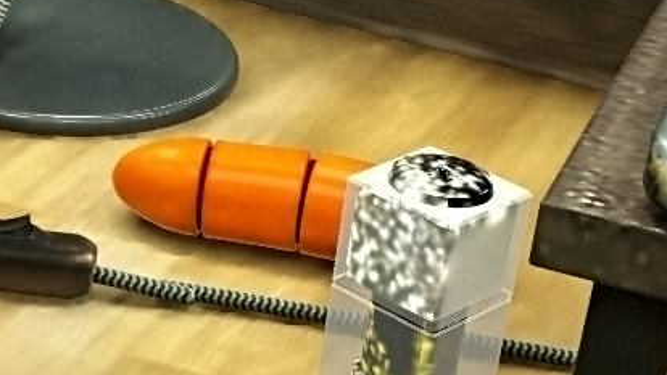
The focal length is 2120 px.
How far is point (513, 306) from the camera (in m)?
0.698
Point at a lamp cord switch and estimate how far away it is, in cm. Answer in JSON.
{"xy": [70, 258], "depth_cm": 66.2}
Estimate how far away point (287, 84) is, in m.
0.841
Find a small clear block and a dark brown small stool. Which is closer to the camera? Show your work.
Small clear block: pixel (427, 214), depth ≈ 57.1 cm
Dark brown small stool: pixel (666, 351), depth ≈ 44.1 cm
Compare the depths: 44.1 < 57.1
Closer to the camera: dark brown small stool
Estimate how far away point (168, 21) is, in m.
0.861
